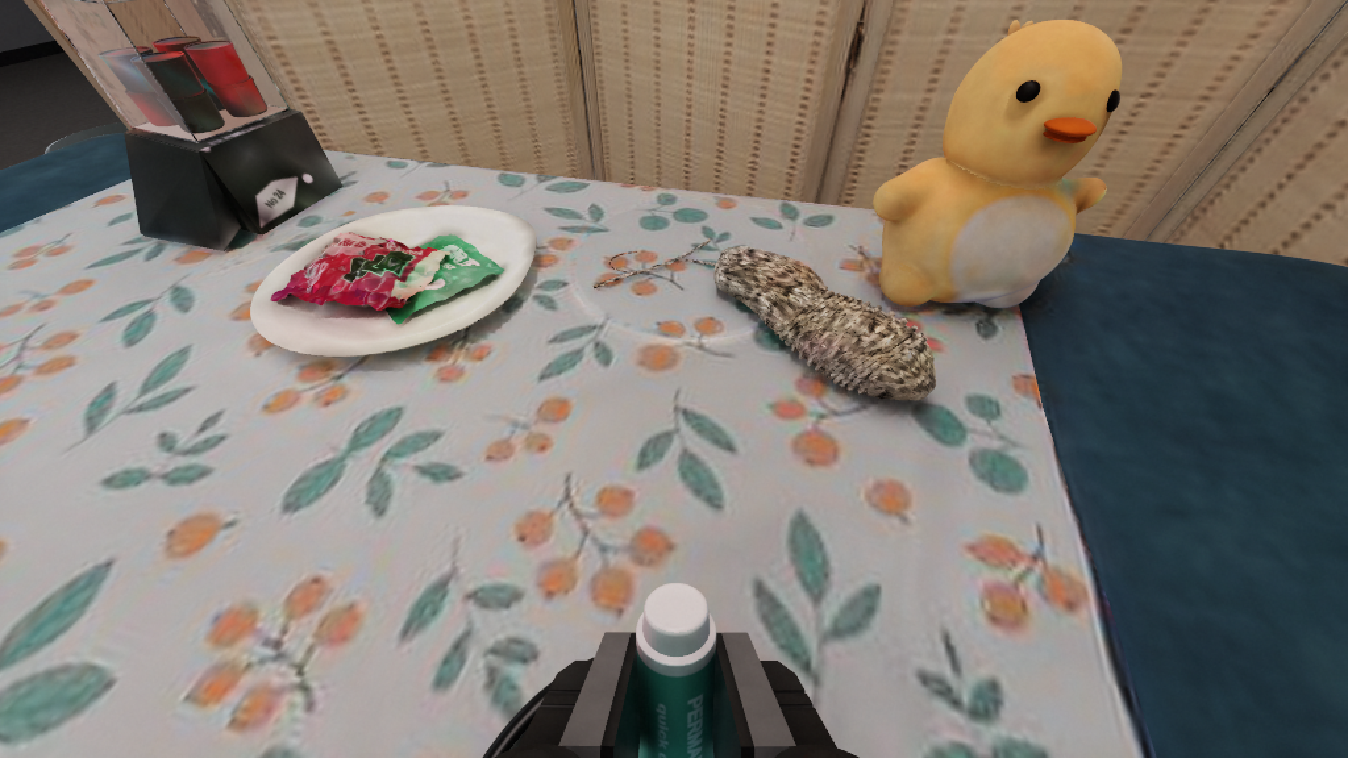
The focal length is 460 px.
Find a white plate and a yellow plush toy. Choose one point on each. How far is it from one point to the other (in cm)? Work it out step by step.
White plate: pixel (445, 319), depth ≈ 35.6 cm
Yellow plush toy: pixel (1002, 208), depth ≈ 31.3 cm
Difference across the image ≈ 40.5 cm
Depth difference = 35.6 − 31.3 = 4.3 cm
Straight-line distance = √(difference across the image² + depth difference²) = √(40.5² + 4.3²) = 40.7 cm
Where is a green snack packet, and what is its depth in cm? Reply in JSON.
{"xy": [453, 269], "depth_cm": 38.4}
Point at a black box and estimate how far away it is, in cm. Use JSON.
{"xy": [196, 186], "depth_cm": 40.3}
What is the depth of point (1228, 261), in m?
0.418
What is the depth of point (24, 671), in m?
0.199
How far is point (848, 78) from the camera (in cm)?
61.6
